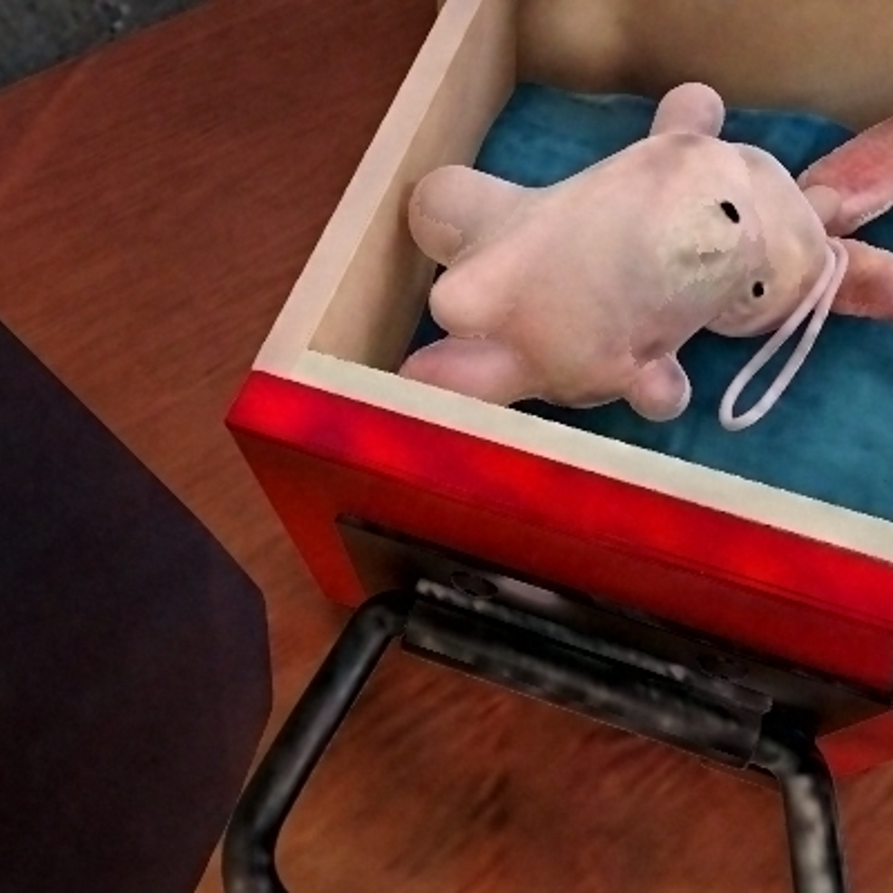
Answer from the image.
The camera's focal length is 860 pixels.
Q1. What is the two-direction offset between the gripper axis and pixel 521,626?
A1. Left: 0.1 inches / down: 1.1 inches

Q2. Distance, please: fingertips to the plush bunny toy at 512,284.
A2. Roughly 2.8 inches

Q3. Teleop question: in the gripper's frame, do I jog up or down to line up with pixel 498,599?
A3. Down

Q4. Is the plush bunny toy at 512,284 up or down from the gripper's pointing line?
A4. Up

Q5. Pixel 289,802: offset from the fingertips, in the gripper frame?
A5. Left: 1.5 inches / down: 2.1 inches / forward: 1.7 inches

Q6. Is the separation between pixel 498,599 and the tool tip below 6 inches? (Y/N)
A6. Y

